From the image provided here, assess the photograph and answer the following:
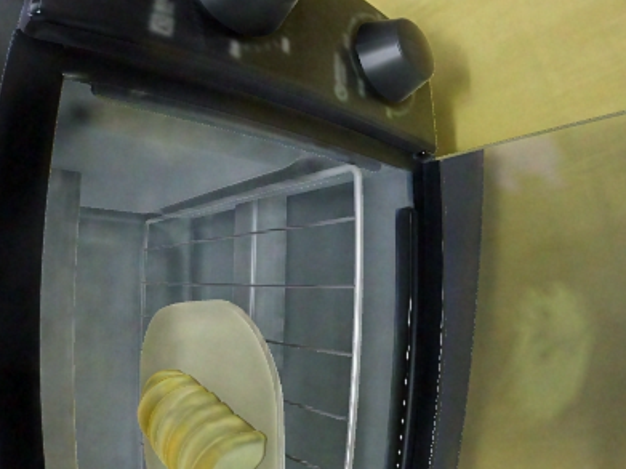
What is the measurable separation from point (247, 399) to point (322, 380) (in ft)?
0.164

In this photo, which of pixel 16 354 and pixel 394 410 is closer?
pixel 16 354

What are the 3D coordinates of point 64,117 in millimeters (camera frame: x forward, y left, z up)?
(126, 82, 41)

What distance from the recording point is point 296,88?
0.453 feet

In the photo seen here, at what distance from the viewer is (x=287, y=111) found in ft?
0.479

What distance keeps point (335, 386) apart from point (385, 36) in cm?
17.0

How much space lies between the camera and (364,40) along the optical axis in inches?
6.37

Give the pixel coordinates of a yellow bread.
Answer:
(194,412)

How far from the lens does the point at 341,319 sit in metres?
0.225

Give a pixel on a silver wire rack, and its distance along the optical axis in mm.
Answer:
[359, 232], 163 mm

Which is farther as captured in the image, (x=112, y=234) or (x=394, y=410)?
(x=112, y=234)

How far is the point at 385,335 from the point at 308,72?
0.125 m

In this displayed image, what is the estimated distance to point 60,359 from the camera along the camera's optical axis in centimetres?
16.5

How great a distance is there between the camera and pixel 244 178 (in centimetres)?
20.1

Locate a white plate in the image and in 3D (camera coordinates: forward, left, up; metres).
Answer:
(189, 330), at (0.234, 0.068, -0.054)

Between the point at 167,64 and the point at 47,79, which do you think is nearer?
the point at 47,79

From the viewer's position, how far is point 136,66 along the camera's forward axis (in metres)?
0.108

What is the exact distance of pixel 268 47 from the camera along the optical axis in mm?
131

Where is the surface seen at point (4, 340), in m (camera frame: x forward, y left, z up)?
(0.079, 0.069, -0.024)
